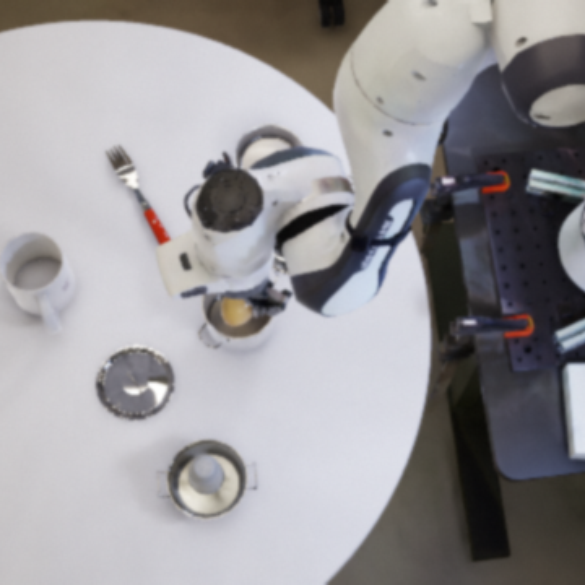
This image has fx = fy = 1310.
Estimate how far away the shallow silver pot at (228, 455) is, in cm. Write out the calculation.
Physical span ≈ 10.3 cm
Edges: (178, 506), (237, 452)
Span in the image = √((237 - 178)² + (506 - 452)²) = 80 px
Depth = focal length · physical span / span in the image = 1310 · 10.3 / 80 = 168.7 cm
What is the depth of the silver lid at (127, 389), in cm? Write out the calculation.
Physical span ≈ 9.9 cm
Edges: (107, 410), (162, 355)
Span in the image = √((162 - 107)² + (410 - 355)²) = 78 px
Depth = focal length · physical span / span in the image = 1310 · 9.9 / 78 = 166.3 cm
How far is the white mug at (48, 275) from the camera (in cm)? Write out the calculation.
Physical span ≈ 8.2 cm
Edges: (14, 298), (68, 263)
Span in the image = √((68 - 14)² + (298 - 263)²) = 64 px
Depth = focal length · physical span / span in the image = 1310 · 8.2 / 64 = 167.8 cm
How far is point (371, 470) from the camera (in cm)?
170.0
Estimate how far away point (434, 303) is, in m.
2.488
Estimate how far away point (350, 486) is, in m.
1.691
